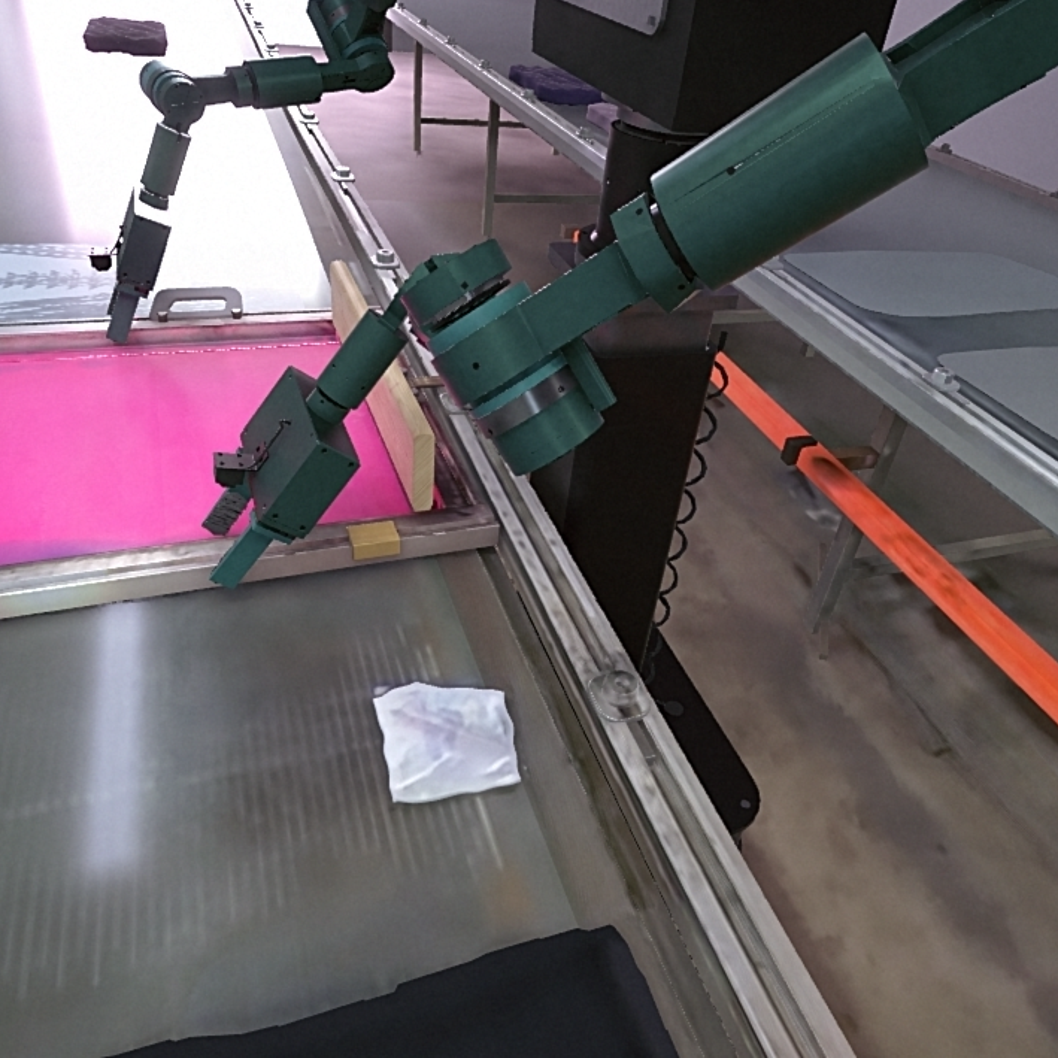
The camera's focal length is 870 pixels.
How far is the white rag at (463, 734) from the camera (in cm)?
69.9
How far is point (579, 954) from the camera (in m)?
0.575
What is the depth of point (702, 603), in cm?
209.4
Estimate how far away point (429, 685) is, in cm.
75.1
